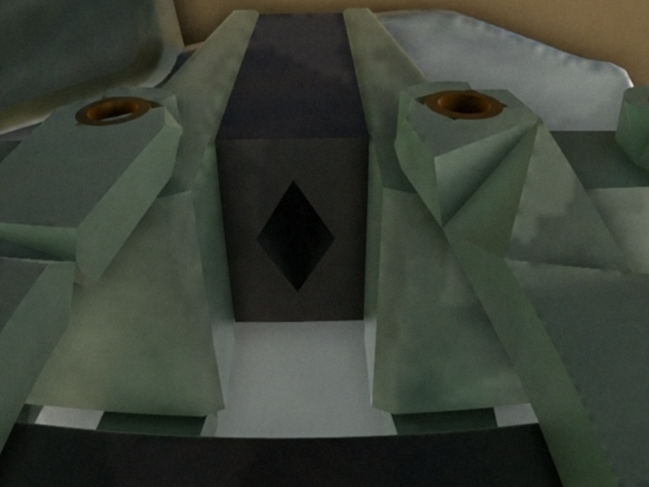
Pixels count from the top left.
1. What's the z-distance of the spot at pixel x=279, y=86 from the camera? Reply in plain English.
Measured from the camera, the spot at pixel x=279, y=86 is 6.4 cm away.
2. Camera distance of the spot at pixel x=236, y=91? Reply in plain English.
The spot at pixel x=236, y=91 appears at a camera distance of 6.3 cm.
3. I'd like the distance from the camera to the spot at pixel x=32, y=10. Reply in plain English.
The estimated depth of the spot at pixel x=32, y=10 from the camera is 8.1 cm.
